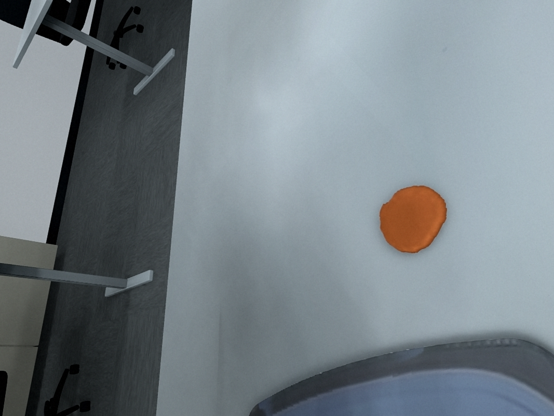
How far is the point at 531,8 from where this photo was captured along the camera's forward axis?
23.1cm

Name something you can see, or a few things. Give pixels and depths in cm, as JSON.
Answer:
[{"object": "orange disc", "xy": [407, 233], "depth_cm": 25.1}]

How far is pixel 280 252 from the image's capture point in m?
0.342

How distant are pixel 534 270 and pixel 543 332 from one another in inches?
1.18

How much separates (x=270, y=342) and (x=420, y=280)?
0.141m

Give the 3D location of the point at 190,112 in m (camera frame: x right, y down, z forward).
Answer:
(-0.116, -0.127, 0.543)

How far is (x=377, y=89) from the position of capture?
0.306 meters

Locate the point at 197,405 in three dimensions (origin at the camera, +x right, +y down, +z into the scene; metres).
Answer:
(-0.074, 0.182, 0.375)

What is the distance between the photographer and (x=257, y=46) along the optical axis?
0.456 meters

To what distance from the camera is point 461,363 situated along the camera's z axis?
0.207 meters

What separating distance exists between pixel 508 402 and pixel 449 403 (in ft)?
0.098

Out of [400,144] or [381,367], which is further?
[400,144]

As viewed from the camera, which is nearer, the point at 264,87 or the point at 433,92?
the point at 433,92

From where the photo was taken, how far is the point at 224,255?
1.321 ft

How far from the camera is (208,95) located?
1.691 feet

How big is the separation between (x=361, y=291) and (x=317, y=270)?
44 mm

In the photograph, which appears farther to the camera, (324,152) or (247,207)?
(247,207)

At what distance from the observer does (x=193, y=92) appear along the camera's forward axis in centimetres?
55.0
